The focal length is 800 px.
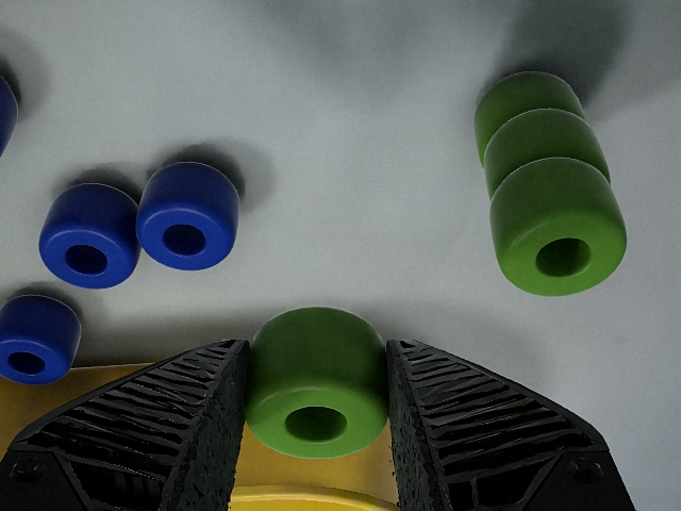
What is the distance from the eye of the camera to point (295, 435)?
154 millimetres

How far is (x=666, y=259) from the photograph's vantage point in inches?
10.04

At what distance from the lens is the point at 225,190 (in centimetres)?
22.3

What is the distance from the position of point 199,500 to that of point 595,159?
115 millimetres

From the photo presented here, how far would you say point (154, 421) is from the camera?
12.1 cm

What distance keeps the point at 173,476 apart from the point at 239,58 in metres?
0.125

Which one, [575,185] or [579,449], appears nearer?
[579,449]

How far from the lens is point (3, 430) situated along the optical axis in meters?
0.269

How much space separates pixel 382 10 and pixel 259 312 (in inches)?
4.63

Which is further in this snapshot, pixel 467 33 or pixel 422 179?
pixel 422 179

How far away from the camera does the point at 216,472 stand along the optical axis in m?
0.128

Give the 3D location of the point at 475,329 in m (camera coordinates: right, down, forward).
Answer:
(0.047, 0.026, 0.280)

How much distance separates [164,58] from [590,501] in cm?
15.1

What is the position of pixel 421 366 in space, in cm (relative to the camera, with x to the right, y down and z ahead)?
(1.4, 1.9, 13.9)

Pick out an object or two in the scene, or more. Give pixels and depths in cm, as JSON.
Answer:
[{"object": "blue bead", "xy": [187, 198], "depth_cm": 21.4}, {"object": "green bead", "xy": [316, 388], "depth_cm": 14.3}]

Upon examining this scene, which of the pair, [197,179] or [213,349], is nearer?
[213,349]

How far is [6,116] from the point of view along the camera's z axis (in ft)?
0.665

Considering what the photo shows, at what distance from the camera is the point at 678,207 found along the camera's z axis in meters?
0.239
